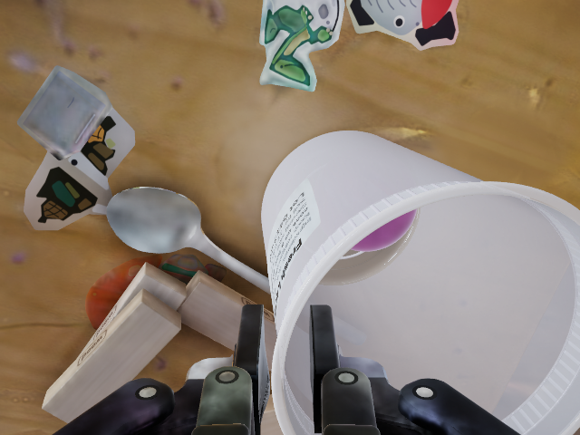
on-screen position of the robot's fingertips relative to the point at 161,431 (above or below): above
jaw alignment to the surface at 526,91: 0.123 m right / 0.057 m up
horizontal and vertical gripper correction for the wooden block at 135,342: 0.074 m left / 0.053 m down
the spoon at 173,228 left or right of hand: left
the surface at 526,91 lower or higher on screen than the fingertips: higher
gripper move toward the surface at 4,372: 0.149 m left / 0.081 m down / 0.096 m forward
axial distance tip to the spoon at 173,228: 0.110 m
